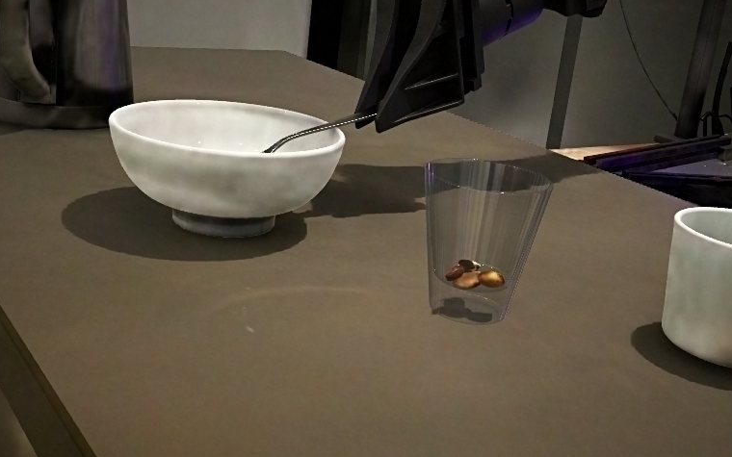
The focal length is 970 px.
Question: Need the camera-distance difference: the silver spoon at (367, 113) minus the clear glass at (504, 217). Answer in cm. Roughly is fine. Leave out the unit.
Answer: 19

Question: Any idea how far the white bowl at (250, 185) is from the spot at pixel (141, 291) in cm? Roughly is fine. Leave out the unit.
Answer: 10

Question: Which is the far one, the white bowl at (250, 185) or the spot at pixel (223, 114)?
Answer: spot at pixel (223, 114)

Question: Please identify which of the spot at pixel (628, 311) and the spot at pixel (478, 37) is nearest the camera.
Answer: spot at pixel (628, 311)

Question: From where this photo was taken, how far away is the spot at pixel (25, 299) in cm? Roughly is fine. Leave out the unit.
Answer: 54

